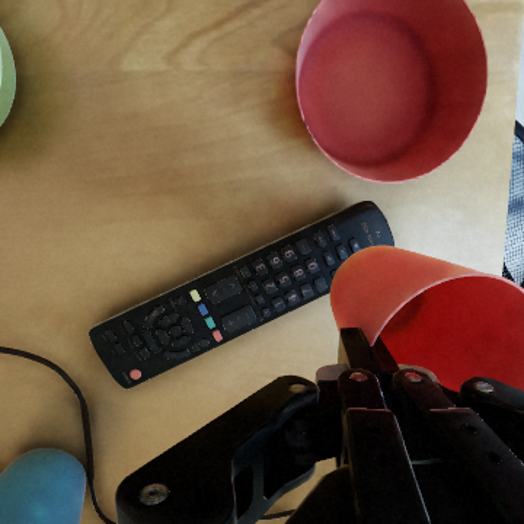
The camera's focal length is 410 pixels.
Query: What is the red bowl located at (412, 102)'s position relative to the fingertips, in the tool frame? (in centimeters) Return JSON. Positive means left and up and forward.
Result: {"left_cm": -6.5, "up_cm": 11.3, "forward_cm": 15.5}
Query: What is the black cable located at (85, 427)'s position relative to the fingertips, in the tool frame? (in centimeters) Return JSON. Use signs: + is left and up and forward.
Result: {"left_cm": 17.1, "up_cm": -11.5, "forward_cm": 11.2}
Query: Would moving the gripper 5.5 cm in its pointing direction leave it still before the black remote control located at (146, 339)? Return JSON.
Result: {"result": true}
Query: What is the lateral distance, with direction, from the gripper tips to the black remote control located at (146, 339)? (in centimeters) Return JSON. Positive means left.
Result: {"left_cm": 11.7}
